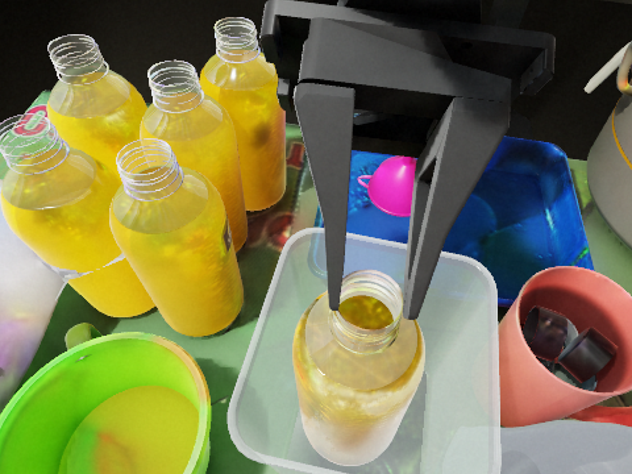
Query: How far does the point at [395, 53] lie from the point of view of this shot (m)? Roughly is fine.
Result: Estimated at 0.14 m.
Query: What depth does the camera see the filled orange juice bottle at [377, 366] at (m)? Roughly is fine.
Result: Maybe 0.17 m.
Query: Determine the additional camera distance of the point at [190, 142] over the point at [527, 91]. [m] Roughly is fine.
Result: Around 0.12 m deeper.
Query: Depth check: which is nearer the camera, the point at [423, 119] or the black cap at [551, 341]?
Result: The closer one is the point at [423, 119].
